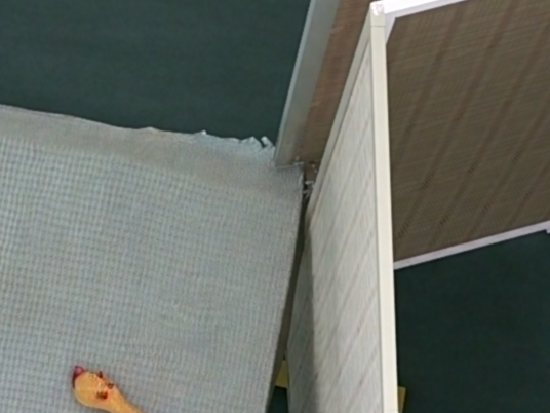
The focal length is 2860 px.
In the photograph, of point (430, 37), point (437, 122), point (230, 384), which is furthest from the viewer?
point (230, 384)

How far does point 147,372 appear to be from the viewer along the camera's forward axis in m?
4.049

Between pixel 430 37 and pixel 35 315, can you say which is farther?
pixel 35 315

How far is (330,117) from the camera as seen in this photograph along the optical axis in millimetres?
3880

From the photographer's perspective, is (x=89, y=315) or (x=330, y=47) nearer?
(x=330, y=47)

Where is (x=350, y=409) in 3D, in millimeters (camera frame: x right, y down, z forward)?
(93, 249, 3513)

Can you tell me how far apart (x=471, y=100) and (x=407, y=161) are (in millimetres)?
297

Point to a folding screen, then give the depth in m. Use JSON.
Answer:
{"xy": [400, 45], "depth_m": 3.313}

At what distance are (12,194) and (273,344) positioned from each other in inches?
16.99

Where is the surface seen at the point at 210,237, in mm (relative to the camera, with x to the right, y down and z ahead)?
(-92, 45, 4099)

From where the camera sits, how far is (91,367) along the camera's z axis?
404.8 cm

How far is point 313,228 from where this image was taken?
4.078m

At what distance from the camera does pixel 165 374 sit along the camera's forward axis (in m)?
4.050

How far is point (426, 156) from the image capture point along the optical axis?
3.990 m

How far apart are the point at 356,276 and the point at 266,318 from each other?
0.715 m

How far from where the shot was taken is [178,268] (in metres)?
4.086

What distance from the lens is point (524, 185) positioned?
4.425 metres

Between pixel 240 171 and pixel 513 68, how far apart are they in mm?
643
